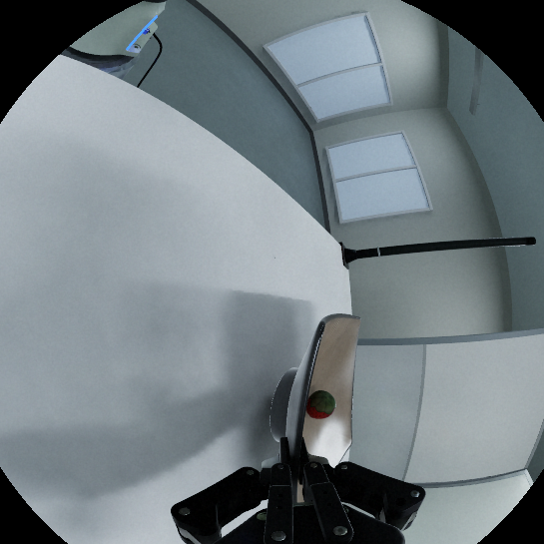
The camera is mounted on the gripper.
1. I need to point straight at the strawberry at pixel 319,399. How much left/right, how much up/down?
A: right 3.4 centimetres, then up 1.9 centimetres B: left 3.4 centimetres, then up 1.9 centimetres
A: right 3.4 centimetres, then up 1.9 centimetres
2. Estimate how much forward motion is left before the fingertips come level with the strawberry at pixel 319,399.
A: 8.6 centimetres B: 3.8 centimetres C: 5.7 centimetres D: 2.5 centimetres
C: 5.7 centimetres
